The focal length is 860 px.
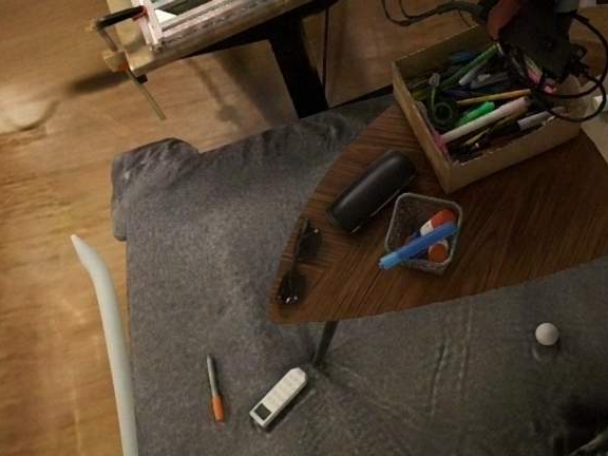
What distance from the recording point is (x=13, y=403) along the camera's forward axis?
2335 millimetres

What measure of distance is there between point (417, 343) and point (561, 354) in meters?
0.28

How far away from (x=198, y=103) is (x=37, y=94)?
532 millimetres

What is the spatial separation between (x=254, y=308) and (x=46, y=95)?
49.01 inches

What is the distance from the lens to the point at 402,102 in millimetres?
1371

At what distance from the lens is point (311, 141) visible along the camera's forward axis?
1964 mm

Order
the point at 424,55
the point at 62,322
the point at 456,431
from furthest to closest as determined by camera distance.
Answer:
the point at 62,322, the point at 456,431, the point at 424,55

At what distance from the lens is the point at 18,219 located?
8.344 ft

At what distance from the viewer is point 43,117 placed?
8.726 ft

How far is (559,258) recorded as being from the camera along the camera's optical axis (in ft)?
4.26

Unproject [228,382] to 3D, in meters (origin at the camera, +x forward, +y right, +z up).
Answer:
(1.797, -0.158, -0.323)

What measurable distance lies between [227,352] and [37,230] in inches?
38.02

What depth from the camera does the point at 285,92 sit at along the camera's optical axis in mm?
2544

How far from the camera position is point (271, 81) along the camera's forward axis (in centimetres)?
256.5

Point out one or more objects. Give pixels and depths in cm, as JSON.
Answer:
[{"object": "black glasses case", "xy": [372, 193], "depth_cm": 134.0}, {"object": "green correction roller", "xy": [437, 103], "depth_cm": 133.9}, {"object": "green pencil", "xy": [471, 67], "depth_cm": 134.7}, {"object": "sunglasses", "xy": [298, 284], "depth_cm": 134.7}, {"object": "container", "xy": [413, 263], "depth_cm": 128.3}]

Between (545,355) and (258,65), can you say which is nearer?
(545,355)

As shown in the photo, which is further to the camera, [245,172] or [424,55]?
[245,172]

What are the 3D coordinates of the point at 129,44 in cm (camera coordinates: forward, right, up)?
(177.7, -36.0, 37.8)
